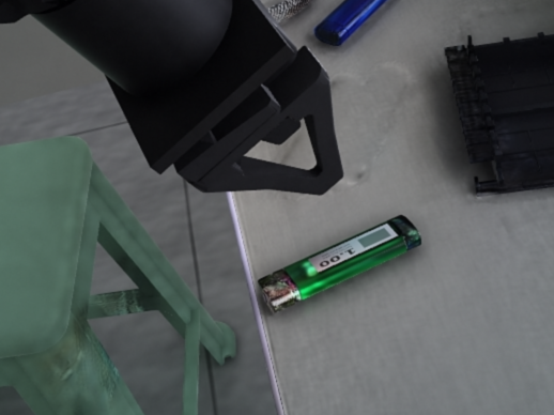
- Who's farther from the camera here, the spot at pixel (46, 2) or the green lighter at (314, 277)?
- the green lighter at (314, 277)
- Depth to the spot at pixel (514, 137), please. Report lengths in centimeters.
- about 52.7 centimeters
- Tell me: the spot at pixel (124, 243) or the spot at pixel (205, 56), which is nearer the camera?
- the spot at pixel (205, 56)
